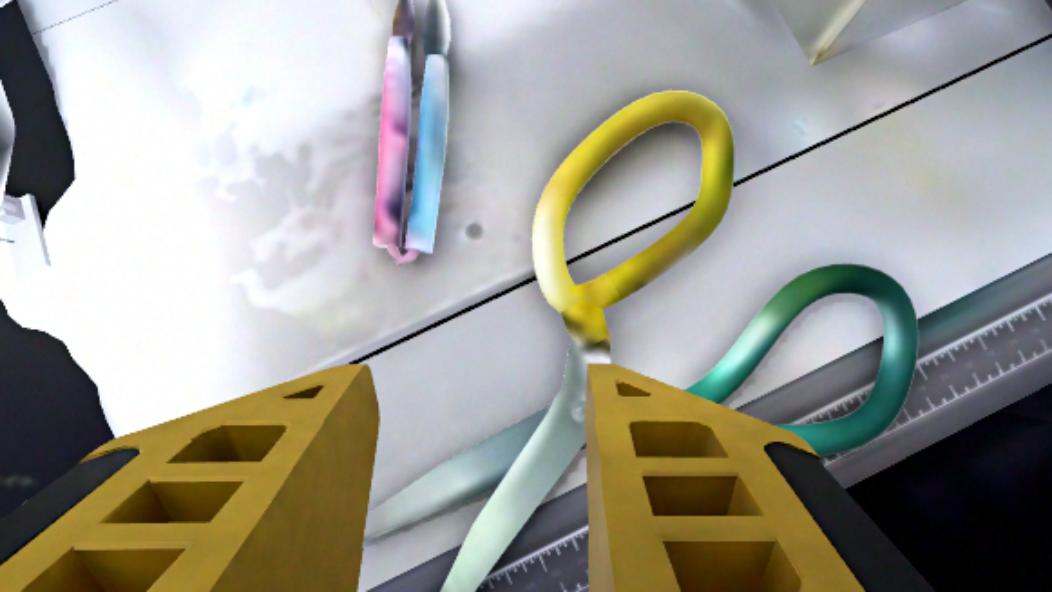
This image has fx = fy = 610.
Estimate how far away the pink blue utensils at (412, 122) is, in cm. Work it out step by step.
Real size: about 2.5 cm
Opposite edges: (380, 121), (447, 125)
Size in pixels = sqrt((447 - 380)^2 + (125 - 121)^2) = 67 px
Depth = focal length * real size / size in pixels = 610 * 2.5 / 67 = 22.8 cm
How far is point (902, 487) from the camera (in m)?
0.417
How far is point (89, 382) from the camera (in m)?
0.223
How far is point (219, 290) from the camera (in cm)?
23.1
